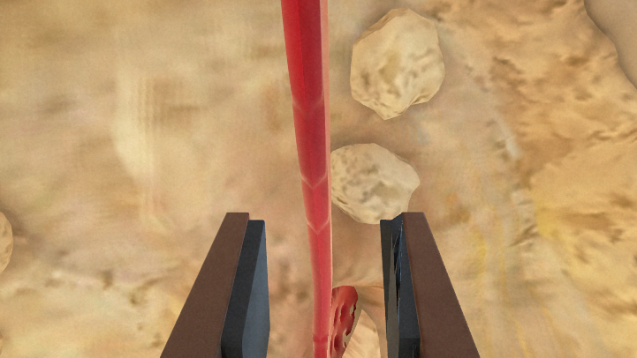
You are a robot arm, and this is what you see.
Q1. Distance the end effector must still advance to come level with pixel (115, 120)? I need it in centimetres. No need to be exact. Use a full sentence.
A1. To be level with pixel (115, 120), the gripper must still advance 10 cm.

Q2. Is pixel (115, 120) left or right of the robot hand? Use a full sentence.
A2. To center on pixel (115, 120), the arm must translate left.

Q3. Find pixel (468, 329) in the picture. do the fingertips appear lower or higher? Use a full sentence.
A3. In the picture, the fingertips appear higher than pixel (468, 329).

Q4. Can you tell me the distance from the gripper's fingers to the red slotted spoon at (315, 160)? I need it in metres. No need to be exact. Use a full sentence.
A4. Measured from the fingertips, the red slotted spoon at (315, 160) is 0.02 m away.

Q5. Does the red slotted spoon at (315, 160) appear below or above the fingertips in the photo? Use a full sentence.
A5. The red slotted spoon at (315, 160) appears above the fingertips in the photo.

